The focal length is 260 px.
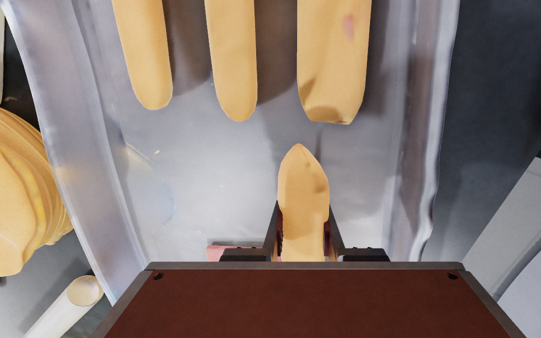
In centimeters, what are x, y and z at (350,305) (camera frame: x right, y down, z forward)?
(3.2, 5.4, 9.8)

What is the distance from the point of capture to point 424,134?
169mm

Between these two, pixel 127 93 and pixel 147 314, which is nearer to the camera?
pixel 147 314

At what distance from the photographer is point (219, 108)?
9.99 inches

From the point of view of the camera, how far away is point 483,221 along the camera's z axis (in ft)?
0.694

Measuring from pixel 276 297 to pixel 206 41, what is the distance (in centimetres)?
21.5

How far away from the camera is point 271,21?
214mm

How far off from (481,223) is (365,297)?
18.5 centimetres

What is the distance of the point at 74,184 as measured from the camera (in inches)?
11.44

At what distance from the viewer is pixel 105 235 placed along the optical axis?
0.322 m

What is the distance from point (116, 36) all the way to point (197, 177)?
0.483ft

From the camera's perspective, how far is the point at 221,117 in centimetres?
25.6

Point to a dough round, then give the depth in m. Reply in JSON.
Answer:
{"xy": [17, 161], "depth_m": 0.258}

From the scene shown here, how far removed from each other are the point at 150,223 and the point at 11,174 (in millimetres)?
127

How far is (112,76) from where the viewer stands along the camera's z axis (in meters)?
0.279

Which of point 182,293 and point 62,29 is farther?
point 62,29

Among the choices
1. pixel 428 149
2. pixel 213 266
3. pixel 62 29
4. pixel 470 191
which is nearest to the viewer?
pixel 213 266

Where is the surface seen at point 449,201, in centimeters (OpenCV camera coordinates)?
(15.9, 2.9, 21.5)
